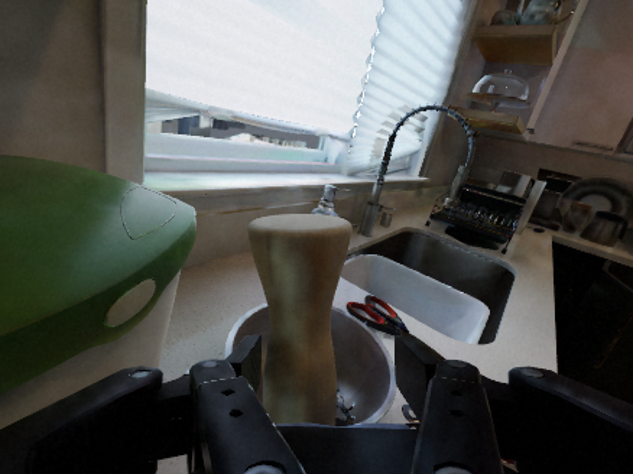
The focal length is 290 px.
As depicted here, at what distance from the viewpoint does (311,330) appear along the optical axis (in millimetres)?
127

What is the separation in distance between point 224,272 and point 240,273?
0.03 m

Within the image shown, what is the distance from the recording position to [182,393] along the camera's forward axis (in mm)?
85

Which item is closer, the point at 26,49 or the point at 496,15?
the point at 26,49

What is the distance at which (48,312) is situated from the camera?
0.14m

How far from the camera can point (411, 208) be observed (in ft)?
5.10

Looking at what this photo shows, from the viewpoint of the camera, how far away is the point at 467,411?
5.7 cm

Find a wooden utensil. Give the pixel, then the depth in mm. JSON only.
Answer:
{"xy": [308, 269], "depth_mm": 114}

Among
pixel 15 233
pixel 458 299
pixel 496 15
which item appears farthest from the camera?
pixel 496 15

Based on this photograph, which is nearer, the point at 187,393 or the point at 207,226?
the point at 187,393

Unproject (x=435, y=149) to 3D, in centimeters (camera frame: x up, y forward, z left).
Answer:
(46.8, 155.9, -63.4)

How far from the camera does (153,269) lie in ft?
0.66

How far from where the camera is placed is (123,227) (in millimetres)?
214

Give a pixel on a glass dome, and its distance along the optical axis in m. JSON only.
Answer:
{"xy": [507, 80], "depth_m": 1.357}

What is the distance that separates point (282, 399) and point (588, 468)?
0.326 feet

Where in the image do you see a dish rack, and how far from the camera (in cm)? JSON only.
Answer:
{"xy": [480, 208], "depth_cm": 148.8}

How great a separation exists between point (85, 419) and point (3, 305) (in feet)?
0.36

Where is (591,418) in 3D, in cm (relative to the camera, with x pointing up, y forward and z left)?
(-4.0, 6.7, -6.0)

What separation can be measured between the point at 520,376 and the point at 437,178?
1868 mm

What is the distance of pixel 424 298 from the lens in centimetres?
89.2
